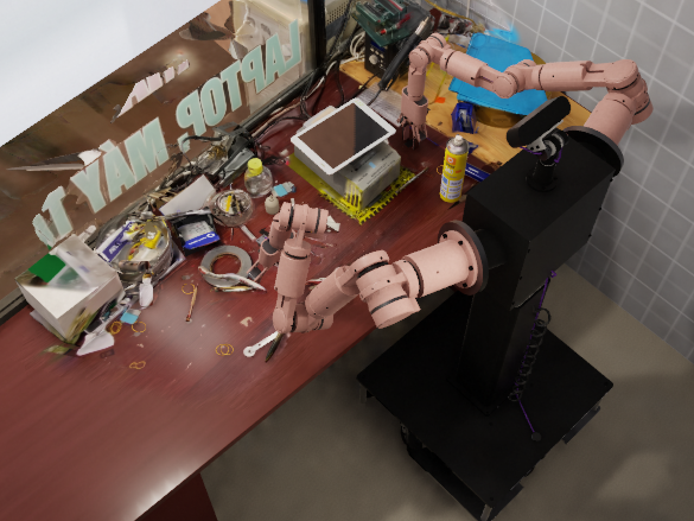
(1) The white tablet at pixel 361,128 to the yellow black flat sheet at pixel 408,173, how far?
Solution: approx. 0.22 meters
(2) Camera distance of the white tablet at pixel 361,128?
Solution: approx. 2.48 meters
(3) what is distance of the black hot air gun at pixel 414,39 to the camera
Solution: approx. 2.67 meters
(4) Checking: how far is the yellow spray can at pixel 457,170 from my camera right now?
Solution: approx. 2.44 meters
